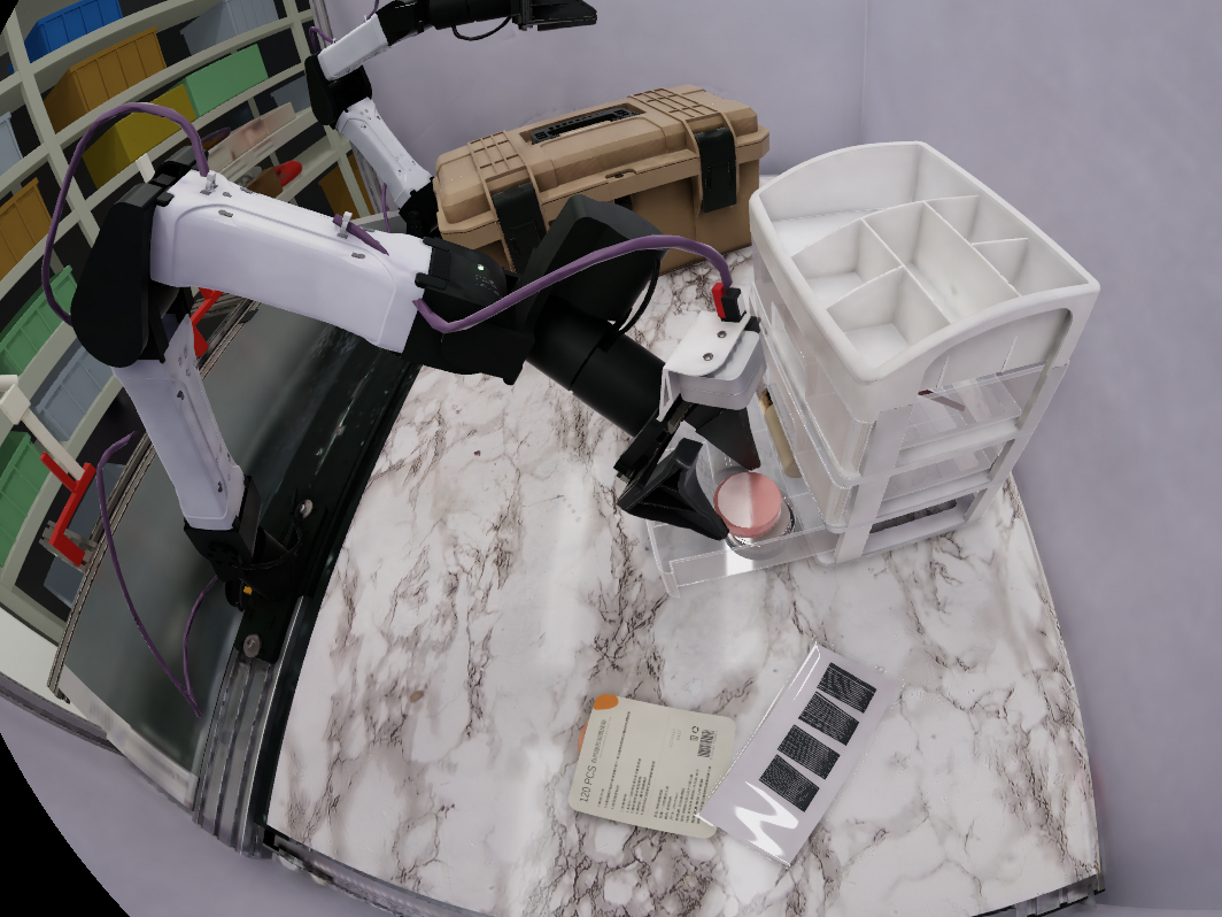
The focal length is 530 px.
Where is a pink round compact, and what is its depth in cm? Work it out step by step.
Position in the image: (760, 500)
Edges: (713, 505), (780, 505)
Size in the image = 780 - 713 = 67 px
Actual size ≈ 5.5 cm
Distance from the camera = focal length · actual size / size in the image = 530 · 5.5 / 67 = 43.5 cm
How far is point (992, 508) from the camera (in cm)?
44.8
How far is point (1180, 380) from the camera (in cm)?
23.6
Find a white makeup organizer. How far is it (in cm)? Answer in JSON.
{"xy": [883, 248], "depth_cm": 32.6}
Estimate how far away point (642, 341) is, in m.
0.662
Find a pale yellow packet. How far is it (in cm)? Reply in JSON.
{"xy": [624, 772], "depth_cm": 31.8}
